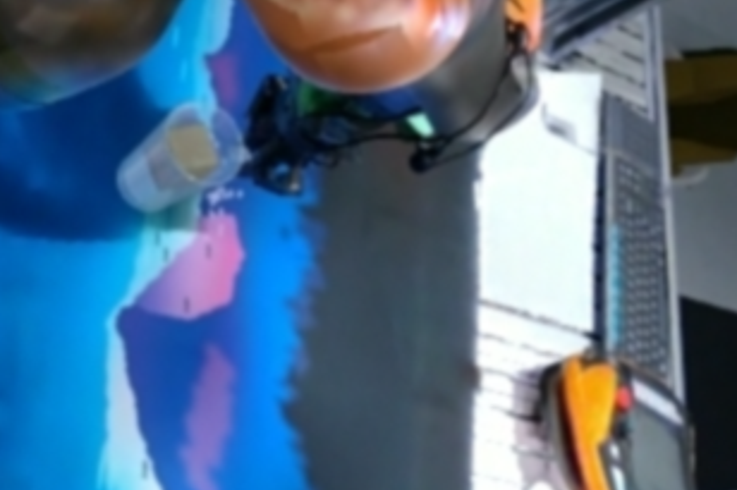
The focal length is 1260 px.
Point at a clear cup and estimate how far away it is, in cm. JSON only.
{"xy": [166, 185], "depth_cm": 127.3}
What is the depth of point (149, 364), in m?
1.300
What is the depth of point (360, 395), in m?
1.454
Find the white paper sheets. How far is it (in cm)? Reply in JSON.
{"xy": [541, 228], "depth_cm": 175.1}
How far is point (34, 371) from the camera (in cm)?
122.0
